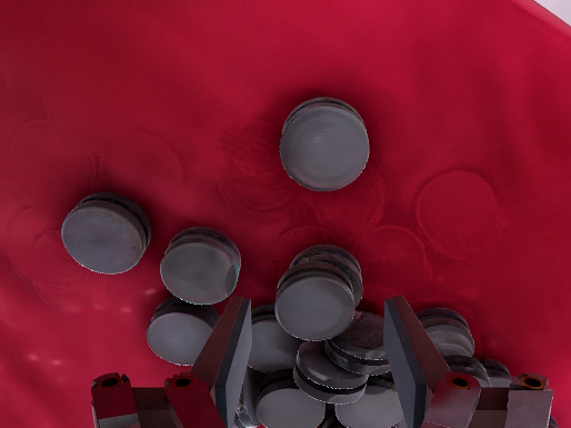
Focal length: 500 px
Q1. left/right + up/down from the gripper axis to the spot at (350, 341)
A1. 1.4 centimeters to the right / 1.5 centimeters down

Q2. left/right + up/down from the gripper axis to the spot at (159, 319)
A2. 7.1 centimeters to the left / 1.3 centimeters down

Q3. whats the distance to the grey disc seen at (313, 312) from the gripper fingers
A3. 0.9 centimeters

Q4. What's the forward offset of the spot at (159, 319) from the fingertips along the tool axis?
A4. 2.5 centimeters

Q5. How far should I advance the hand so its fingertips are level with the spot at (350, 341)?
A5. 0.9 centimeters

